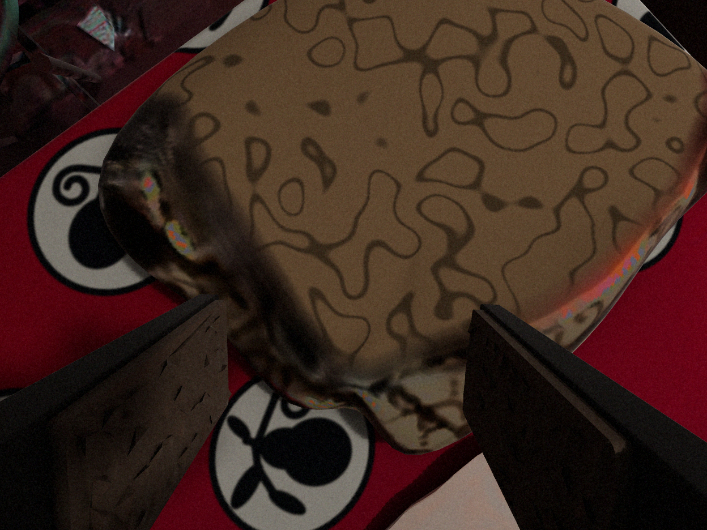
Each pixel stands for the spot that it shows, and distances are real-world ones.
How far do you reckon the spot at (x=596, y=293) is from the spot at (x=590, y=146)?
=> Straight line: 0.104 m.
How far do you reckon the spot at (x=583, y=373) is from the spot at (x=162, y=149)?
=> Straight line: 0.247 m.
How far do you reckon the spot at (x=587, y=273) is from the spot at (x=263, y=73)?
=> Straight line: 0.241 m.
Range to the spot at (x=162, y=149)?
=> Roughly 0.227 m from the viewpoint.
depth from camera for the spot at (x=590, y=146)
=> It's 0.252 m away.
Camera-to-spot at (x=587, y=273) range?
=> 0.223 m, roughly.
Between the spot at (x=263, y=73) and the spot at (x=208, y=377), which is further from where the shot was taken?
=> The spot at (x=263, y=73) lies farther out.
